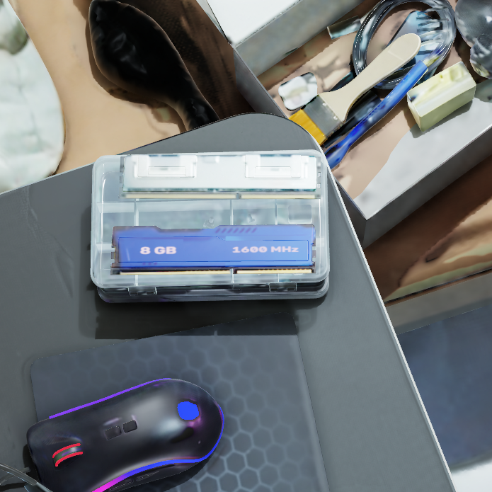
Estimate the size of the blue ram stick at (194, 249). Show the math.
Physical size ≈ 12.8 cm
Endpoints: (114, 250), (312, 248)
Apparent size = √((312 - 114)² + (250 - 248)²) = 198 px
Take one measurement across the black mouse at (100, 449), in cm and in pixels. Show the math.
Physical size ≈ 12.6 cm
Endpoints: (36, 472), (220, 407)
Apparent size = √((220 - 36)² + (472 - 407)²) = 195 px
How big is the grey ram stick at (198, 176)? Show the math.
Physical size ≈ 13.3 cm
Endpoints: (119, 176), (320, 176)
Apparent size = 320 - 119 = 201 px
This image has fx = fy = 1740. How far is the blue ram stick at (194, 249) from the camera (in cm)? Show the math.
Distance from the camera = focal length × physical size / apparent size = 1740 × 12.8 / 198 = 112.5 cm
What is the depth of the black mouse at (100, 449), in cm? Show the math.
Distance from the camera = focal length × physical size / apparent size = 1740 × 12.6 / 195 = 112.4 cm
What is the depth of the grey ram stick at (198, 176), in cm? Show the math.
Distance from the camera = focal length × physical size / apparent size = 1740 × 13.3 / 201 = 115.1 cm
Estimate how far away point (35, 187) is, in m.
1.210
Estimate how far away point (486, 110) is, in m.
1.574
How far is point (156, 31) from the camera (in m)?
1.553
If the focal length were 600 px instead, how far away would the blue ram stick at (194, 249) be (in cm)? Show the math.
Distance from the camera = focal length × physical size / apparent size = 600 × 12.8 / 198 = 38.8 cm
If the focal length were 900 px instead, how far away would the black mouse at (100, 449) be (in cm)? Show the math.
Distance from the camera = focal length × physical size / apparent size = 900 × 12.6 / 195 = 58.2 cm
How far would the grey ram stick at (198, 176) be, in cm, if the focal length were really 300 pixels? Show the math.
Distance from the camera = focal length × physical size / apparent size = 300 × 13.3 / 201 = 19.9 cm
